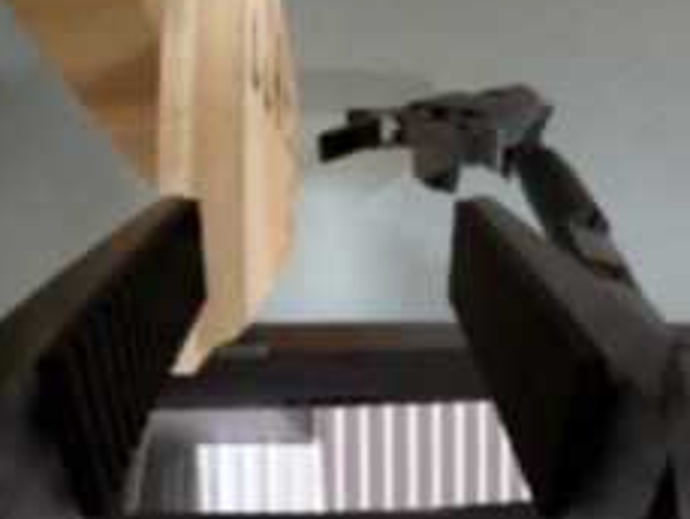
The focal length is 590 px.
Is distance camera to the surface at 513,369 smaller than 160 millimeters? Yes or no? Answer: yes
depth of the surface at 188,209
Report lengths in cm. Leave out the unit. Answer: 10.1
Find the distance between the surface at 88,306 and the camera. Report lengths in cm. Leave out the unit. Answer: 6.1
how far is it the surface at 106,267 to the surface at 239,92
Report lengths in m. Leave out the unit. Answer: 0.067
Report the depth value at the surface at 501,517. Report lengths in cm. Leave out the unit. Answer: 53.8
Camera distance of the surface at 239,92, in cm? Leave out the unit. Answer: 12.6
